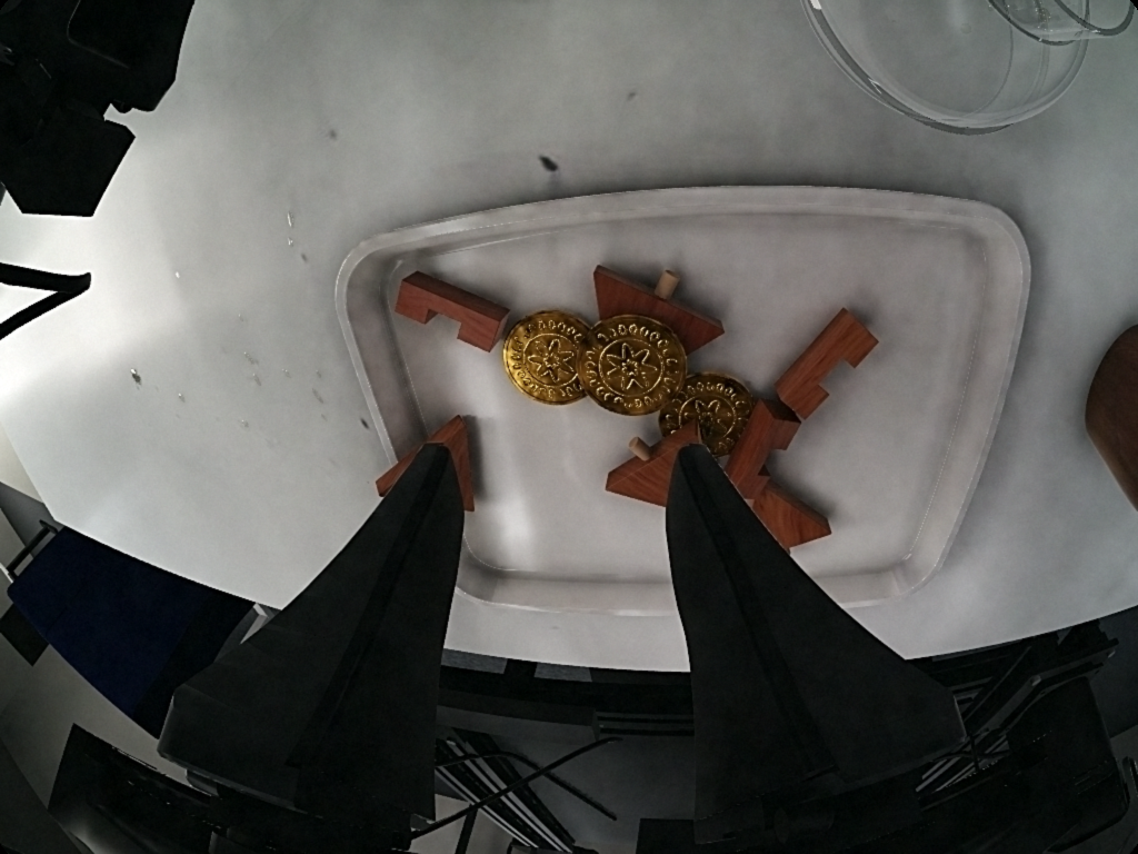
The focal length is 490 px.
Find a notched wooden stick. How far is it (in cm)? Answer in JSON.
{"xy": [799, 384], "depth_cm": 14.0}
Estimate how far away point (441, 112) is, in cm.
12.8
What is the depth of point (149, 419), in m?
0.236
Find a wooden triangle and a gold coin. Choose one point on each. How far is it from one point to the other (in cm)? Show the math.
Wooden triangle: pixel (677, 316), depth: about 14.0 cm
Gold coin: pixel (636, 383), depth: about 15.2 cm
Gap across the image: about 2.2 cm
Depth gap = 15.2 - 14.0 = 1.2 cm
Total distance = sqrt(gap across the image^2 + depth gap^2) = sqrt(2.2^2 + 1.2^2) = 2.5 cm
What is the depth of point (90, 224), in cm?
16.5
